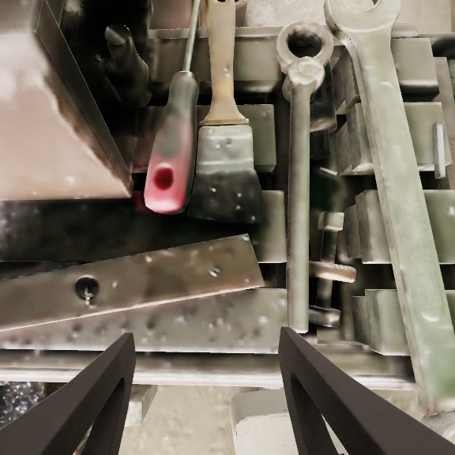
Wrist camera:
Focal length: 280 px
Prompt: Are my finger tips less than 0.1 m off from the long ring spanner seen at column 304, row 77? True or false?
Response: False

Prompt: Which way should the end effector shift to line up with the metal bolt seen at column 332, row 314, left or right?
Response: Right

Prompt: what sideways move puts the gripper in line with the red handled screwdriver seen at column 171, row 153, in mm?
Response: Left 20 mm

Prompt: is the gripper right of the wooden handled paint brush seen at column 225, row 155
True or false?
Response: False

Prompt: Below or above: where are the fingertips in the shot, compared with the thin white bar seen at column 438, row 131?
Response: Below

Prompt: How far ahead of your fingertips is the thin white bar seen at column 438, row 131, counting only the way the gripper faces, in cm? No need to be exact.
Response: Roughly 11 cm

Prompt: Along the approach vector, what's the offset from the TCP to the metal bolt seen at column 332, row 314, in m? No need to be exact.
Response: Roughly 0.06 m

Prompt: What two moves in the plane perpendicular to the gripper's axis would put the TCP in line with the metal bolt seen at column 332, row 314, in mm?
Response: Right 77 mm, down 33 mm

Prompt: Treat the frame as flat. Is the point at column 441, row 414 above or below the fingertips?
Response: Below

